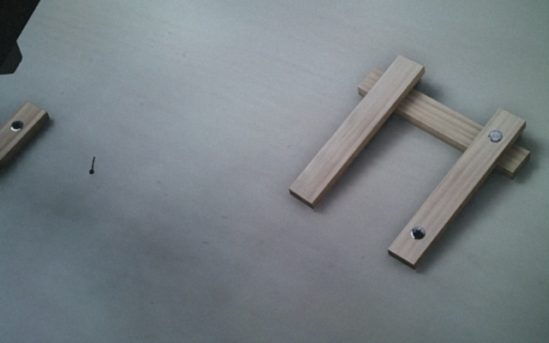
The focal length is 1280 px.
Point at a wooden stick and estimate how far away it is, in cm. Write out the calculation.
Location: (27, 124)
Endpoints: (4, 122), (26, 143)
Span in the image = sqrt((26 - 4)**2 + (143 - 122)**2) = 30 px
True span ~ 1.9 cm
Depth = focal length * true span / span in the image = 1280 * 1.9 / 30 = 81.1 cm
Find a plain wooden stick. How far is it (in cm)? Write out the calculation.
Location: (331, 168)
Endpoints: (345, 120), (369, 140)
Span in the image = sqrt((369 - 345)**2 + (140 - 120)**2) = 31 px
True span ~ 1.9 cm
Depth = focal length * true span / span in the image = 1280 * 1.9 / 31 = 78.5 cm
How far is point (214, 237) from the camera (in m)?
0.719
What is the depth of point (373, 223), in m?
0.713
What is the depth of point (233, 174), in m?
0.743
